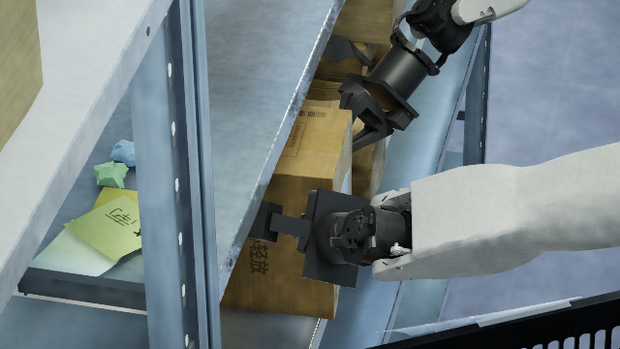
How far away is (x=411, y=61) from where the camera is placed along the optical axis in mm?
2506

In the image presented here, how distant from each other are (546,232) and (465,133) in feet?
6.223

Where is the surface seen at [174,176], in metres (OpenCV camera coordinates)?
(-0.115, 0.002, 1.727)

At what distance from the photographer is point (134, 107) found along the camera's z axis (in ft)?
5.534

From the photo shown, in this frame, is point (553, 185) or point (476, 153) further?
point (476, 153)

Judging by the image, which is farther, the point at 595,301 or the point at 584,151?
the point at 595,301

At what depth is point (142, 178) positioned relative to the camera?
1.731m

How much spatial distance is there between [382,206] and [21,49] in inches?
31.86

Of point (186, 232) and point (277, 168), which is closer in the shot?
point (186, 232)

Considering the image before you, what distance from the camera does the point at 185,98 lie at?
5.578ft

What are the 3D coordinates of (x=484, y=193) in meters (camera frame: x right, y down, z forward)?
(0.180, 0.019, 2.097)

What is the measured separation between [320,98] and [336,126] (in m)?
0.387

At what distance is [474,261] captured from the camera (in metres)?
2.120

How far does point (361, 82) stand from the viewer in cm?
251.7

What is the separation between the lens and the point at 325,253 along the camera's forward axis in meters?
2.258

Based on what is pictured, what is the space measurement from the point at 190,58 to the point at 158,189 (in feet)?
0.389

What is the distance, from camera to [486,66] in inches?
152.92
